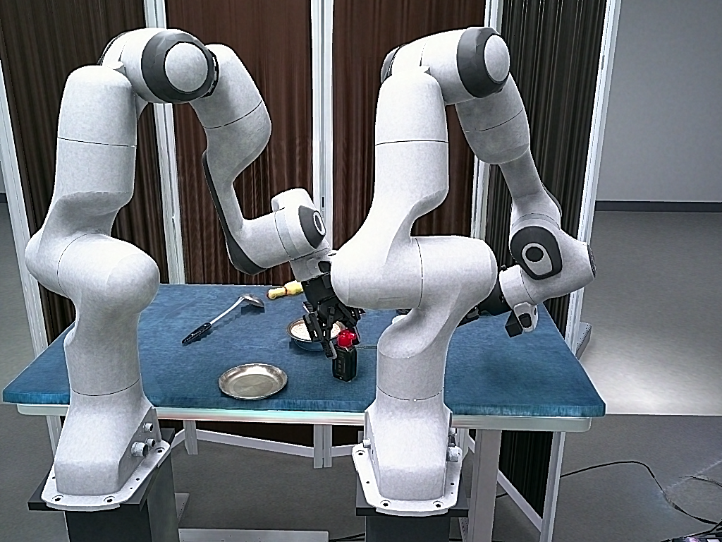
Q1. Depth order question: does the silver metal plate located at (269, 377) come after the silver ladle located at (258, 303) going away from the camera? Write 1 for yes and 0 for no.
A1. 0

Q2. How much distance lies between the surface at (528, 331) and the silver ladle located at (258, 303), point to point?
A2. 0.73 m.

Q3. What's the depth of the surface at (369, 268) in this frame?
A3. 1.00 m.

